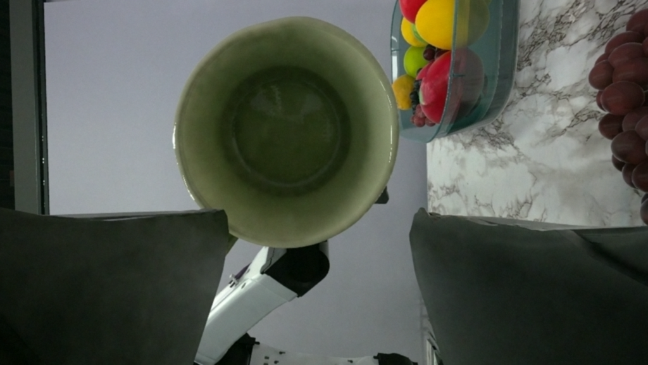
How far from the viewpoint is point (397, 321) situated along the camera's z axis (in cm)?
83.2

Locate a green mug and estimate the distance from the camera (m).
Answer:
(309,103), 0.202 m

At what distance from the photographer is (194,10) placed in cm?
84.5

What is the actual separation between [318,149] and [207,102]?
7.4cm

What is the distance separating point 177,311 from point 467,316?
2.29 inches

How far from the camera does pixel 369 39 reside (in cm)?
83.0

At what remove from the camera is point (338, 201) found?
0.538 ft

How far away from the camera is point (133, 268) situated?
2.10 inches

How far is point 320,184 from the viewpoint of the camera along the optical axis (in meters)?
0.207

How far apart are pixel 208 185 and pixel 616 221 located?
31.4 centimetres

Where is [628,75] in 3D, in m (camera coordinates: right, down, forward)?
(0.194, -0.068, 0.219)

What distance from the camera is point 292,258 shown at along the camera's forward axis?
36.0cm

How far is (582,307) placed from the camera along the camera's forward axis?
0.127 feet

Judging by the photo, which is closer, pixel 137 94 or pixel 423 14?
pixel 423 14

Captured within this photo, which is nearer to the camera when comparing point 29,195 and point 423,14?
point 423,14

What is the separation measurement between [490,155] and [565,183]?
15.5 cm

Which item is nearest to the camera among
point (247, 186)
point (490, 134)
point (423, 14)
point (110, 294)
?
point (110, 294)

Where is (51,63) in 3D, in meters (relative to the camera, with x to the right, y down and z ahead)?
(-0.684, -0.299, 0.863)
